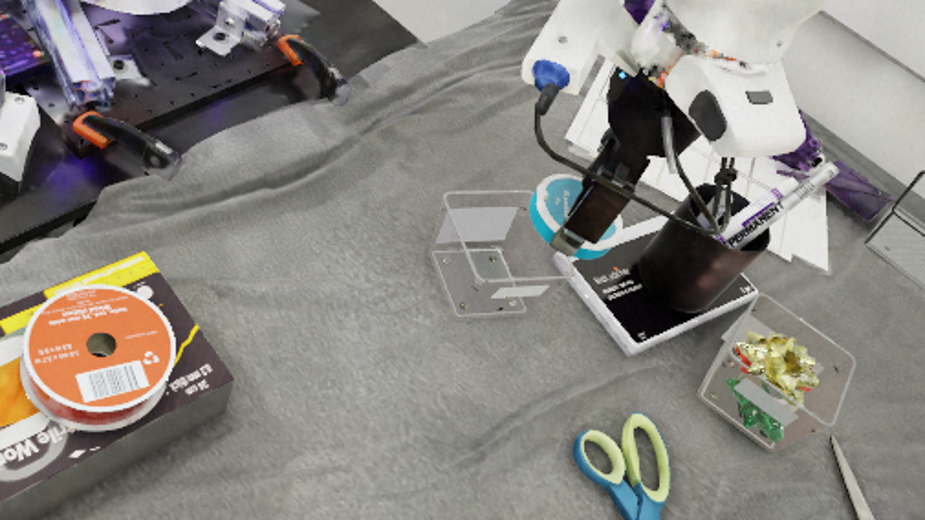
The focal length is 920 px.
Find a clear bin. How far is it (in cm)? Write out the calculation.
Pixel: (497, 260)
Edge pixels: (496, 190), (505, 316)
Apparent size = √((505 − 496)² + (316 − 190)²) = 126 px
True size ≈ 11.5 cm
Distance = focal length × true size ÷ apparent size = 920 × 11.5 ÷ 126 = 84.0 cm
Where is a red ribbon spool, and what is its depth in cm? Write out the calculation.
Pixel: (70, 398)
Edge pixels: (20, 358), (173, 358)
Apparent size = 173 − 20 = 153 px
True size ≈ 9.9 cm
Distance = focal length × true size ÷ apparent size = 920 × 9.9 ÷ 153 = 59.5 cm
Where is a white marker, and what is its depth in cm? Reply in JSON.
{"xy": [750, 211], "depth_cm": 85.7}
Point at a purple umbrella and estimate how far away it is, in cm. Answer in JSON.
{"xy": [847, 189], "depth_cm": 109.8}
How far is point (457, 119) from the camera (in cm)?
103.3
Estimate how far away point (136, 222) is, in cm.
80.2
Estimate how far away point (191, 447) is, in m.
0.68
